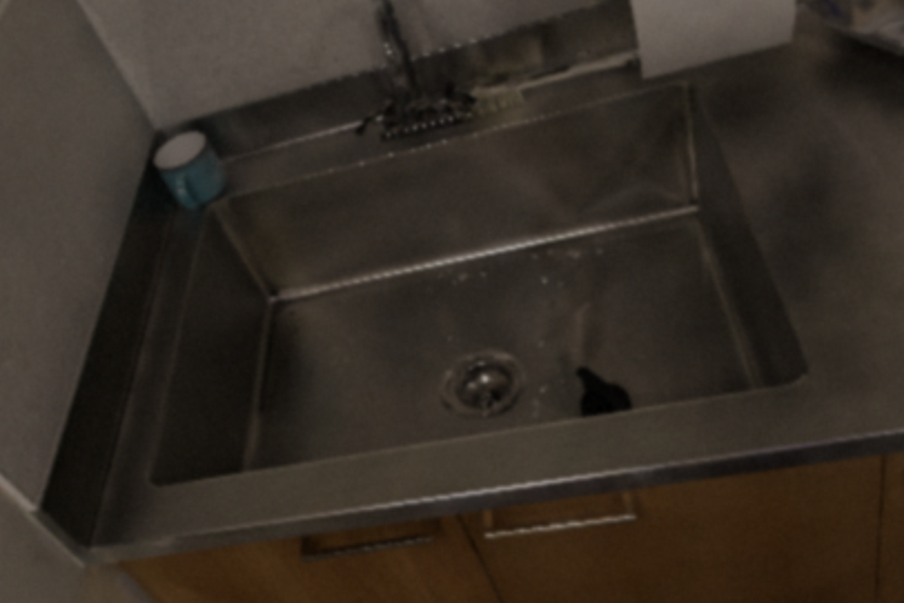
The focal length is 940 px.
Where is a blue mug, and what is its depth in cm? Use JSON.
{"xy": [194, 185], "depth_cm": 156.1}
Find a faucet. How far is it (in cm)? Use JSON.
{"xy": [390, 130], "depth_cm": 151.0}
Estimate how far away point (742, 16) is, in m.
1.200
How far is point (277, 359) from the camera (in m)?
1.624
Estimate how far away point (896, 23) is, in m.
1.297
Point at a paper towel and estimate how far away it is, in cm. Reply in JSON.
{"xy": [700, 21], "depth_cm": 120.6}
